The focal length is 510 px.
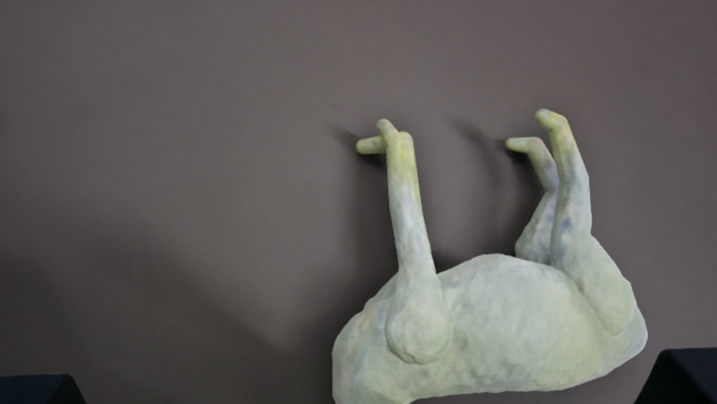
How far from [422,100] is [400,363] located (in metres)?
0.095

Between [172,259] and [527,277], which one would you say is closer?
[527,277]

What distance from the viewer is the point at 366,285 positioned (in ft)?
0.582

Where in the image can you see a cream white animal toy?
(490, 329)

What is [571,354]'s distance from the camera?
143 millimetres

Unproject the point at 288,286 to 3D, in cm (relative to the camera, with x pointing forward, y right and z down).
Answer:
(17.2, -2.4, 2.8)

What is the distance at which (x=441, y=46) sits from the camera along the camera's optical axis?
0.627 feet

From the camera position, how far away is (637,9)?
0.212 meters

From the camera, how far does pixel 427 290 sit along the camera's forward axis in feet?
0.473

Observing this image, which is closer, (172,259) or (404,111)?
(172,259)

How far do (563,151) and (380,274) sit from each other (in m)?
0.073

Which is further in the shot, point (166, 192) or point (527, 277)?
point (166, 192)

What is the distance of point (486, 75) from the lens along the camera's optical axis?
0.194 m

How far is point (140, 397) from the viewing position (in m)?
0.159

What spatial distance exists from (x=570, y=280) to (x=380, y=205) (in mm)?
66

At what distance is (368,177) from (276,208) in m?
0.034

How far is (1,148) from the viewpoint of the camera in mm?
157

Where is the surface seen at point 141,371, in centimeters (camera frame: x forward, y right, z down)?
(16.0, -6.8, 5.3)
